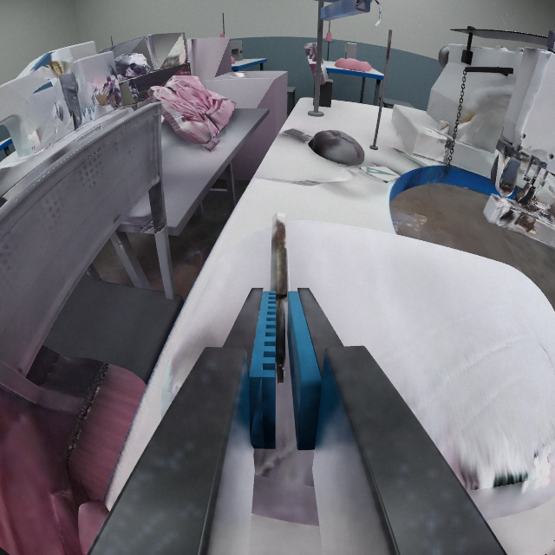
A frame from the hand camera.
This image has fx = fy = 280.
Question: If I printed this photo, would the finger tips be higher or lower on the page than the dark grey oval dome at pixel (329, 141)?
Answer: The finger tips are lower in the photo.

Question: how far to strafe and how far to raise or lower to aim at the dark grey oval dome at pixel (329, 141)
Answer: Just 79 mm to the right and 145 mm up.

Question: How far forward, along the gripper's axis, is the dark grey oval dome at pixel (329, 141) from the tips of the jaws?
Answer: Around 334 mm to go.

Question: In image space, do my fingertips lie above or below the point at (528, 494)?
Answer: In the photo, the fingertips are above the point at (528, 494).

